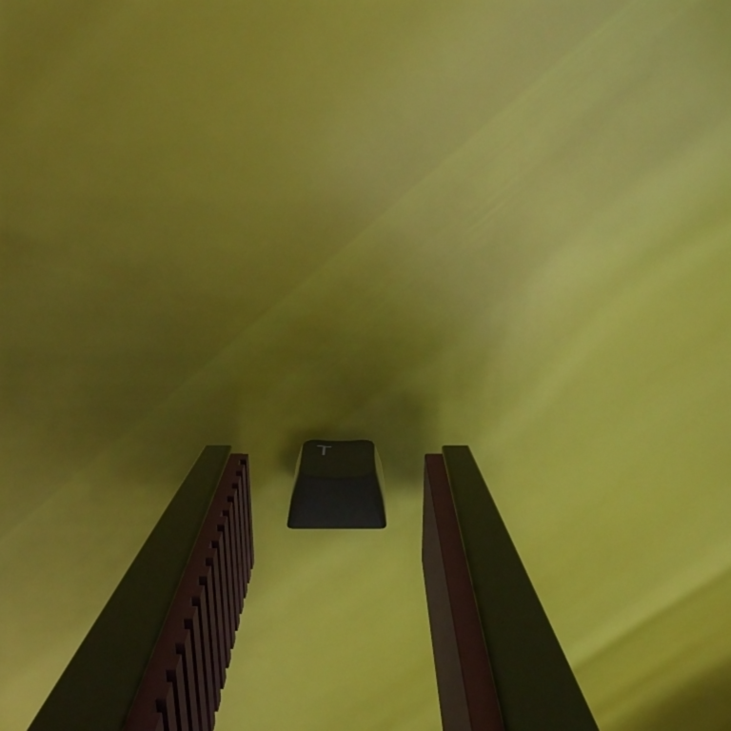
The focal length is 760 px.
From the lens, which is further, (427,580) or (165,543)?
(427,580)

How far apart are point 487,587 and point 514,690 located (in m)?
0.017

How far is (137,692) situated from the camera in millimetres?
75

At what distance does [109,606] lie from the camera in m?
0.087

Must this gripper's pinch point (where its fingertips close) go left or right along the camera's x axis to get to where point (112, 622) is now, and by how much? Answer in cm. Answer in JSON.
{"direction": "left", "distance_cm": 2.3}

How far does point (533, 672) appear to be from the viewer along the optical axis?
77 millimetres

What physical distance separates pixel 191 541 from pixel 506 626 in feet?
0.139

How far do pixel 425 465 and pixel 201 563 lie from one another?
0.140 feet

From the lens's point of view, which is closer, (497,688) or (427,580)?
(497,688)

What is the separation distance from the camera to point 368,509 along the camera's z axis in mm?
135

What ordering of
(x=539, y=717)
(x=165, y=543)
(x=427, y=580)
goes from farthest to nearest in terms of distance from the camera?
(x=427, y=580) → (x=165, y=543) → (x=539, y=717)

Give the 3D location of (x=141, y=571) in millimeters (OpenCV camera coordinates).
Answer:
(-28, 25, 93)

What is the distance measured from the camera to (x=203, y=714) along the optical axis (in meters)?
0.092

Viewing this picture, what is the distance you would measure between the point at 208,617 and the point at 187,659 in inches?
0.47

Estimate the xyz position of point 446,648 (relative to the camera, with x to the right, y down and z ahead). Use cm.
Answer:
(1.0, 3.5, 9.2)

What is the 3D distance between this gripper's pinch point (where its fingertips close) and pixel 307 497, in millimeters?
8

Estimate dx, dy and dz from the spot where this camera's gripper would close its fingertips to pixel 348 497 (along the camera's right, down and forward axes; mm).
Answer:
(2, -2, 6)

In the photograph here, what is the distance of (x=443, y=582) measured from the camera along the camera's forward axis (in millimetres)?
97

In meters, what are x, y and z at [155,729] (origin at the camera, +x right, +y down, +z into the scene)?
(-0.020, 0.034, 0.071)

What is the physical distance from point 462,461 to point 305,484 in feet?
0.099

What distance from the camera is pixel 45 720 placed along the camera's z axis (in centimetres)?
7.1

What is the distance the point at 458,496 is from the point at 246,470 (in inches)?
1.43

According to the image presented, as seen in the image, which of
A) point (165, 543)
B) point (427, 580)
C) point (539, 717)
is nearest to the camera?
point (539, 717)

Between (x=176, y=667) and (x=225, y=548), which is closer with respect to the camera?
(x=176, y=667)

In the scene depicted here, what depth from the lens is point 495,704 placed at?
0.242 feet

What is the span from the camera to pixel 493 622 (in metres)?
0.084
